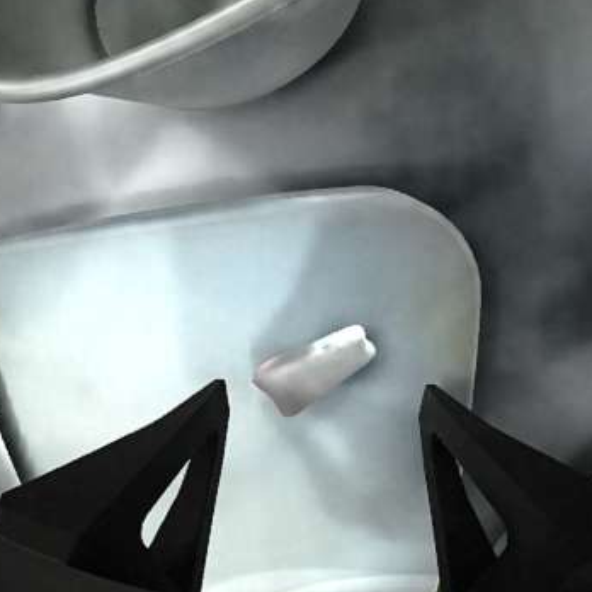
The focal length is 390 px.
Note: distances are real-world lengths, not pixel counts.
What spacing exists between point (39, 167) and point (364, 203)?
139 millimetres

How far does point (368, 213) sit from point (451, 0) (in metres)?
0.09

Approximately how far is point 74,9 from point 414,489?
0.777 feet

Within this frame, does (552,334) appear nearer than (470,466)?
No

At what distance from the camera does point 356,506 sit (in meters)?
0.15

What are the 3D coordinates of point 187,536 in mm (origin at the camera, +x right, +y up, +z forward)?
(-29, -62, 86)

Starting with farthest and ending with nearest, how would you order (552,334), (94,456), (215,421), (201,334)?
(552,334) > (201,334) > (215,421) > (94,456)

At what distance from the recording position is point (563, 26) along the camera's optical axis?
10.4cm

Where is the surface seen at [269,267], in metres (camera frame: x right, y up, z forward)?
(-0.008, 0.008, 0.117)

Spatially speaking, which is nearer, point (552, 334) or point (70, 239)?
point (70, 239)

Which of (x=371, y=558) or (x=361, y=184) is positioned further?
(x=371, y=558)

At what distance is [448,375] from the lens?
126mm

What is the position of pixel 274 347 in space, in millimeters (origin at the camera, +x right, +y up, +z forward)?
(-7, -17, 126)

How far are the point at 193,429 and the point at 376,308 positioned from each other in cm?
6.5

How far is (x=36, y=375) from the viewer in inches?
5.51

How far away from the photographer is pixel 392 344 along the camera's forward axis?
0.403 feet

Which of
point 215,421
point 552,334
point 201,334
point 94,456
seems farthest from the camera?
point 552,334

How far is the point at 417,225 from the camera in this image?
0.11m

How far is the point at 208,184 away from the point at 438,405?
0.11 meters

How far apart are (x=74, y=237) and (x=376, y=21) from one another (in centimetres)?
13.0

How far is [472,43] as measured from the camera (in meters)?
0.11

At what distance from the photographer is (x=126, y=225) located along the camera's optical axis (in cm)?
11.6

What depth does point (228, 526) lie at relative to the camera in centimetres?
16.2
